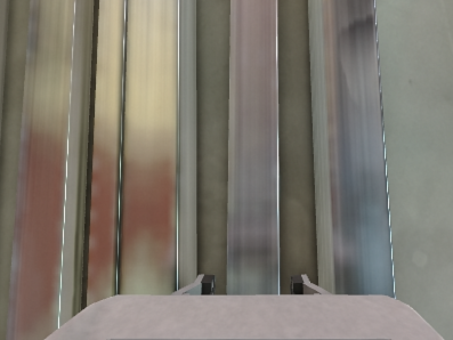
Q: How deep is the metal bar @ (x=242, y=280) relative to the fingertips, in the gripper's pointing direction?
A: That'd be 0.6 cm.
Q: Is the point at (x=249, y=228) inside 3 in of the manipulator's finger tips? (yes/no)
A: Yes.
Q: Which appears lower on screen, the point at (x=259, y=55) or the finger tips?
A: In the picture, the finger tips appear lower than the point at (x=259, y=55).
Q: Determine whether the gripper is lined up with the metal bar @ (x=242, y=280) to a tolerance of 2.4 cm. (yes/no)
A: Yes.
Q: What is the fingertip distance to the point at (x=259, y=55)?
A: 22.1 cm from the fingertips.
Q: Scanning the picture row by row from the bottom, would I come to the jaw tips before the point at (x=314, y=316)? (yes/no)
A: No.
